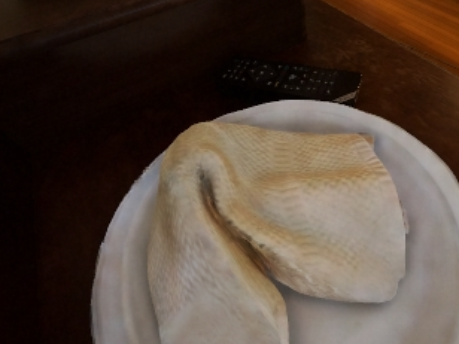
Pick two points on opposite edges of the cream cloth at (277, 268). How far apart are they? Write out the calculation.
Real size: about 16.2 cm
Edge pixels: (147, 259), (402, 277)
Apparent size = sqrt((402 - 147)^2 + (277 - 259)^2) = 256 px
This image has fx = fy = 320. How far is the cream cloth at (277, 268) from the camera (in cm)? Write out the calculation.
Distance = focal length * real size / apparent size = 320 * 16.2 / 256 = 20.2 cm
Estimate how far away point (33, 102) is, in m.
0.31
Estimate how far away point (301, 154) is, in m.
0.25
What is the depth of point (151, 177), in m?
0.26
